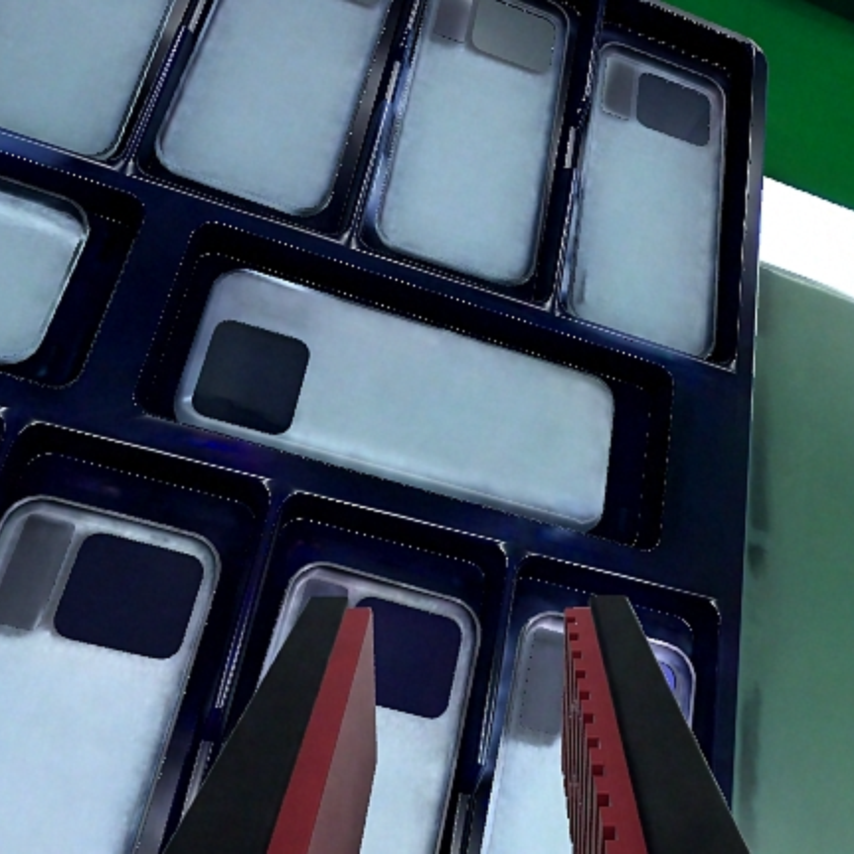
The along-axis distance from the fingertips to the point at (x=32, y=821) works out to 8.7 cm.
Relative to where the gripper currently aims, the point at (x=32, y=821) lies 10.2 cm to the left and 8.3 cm down.
